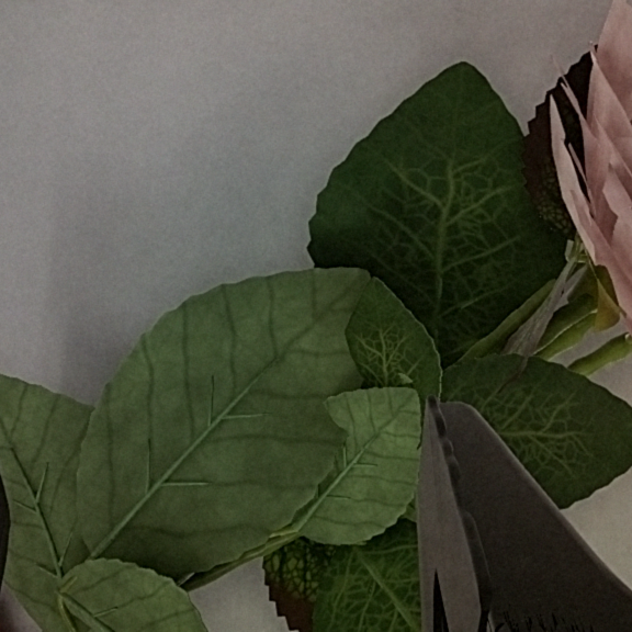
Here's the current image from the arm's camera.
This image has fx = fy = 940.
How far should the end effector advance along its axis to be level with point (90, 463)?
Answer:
It's 4 cm.
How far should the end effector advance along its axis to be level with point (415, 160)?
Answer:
It's 7 cm.
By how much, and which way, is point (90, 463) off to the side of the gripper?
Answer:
From here, 3 cm left.
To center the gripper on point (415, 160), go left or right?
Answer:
Should be right.
